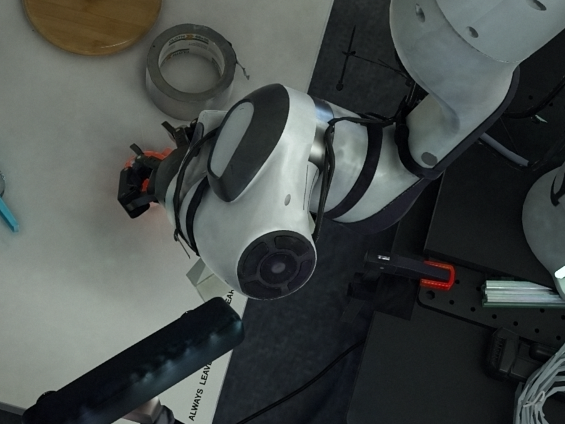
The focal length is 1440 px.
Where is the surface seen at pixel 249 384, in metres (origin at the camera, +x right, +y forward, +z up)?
(-0.053, 2.334, -0.278)

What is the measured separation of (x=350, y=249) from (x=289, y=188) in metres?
1.24

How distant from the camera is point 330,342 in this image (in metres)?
2.38

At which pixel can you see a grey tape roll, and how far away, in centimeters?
(162, 94), 164.5 centimeters

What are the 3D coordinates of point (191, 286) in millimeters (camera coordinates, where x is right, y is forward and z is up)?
(-101, 1611, -83)

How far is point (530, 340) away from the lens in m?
1.62

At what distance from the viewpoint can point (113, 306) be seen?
1592 mm

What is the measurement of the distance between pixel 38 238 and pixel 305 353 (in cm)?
83.8

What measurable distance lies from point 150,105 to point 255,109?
0.49 m

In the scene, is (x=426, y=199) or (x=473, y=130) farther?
(x=426, y=199)

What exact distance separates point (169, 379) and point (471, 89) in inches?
12.36

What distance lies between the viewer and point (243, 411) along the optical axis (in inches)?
91.19

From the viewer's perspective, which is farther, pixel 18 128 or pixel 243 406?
pixel 243 406

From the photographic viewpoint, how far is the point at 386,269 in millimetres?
1611

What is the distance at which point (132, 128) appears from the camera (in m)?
1.67

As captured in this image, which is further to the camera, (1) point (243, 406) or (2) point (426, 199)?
(1) point (243, 406)

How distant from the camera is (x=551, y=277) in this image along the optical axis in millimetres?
1613

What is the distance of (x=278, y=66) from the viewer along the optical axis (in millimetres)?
1723
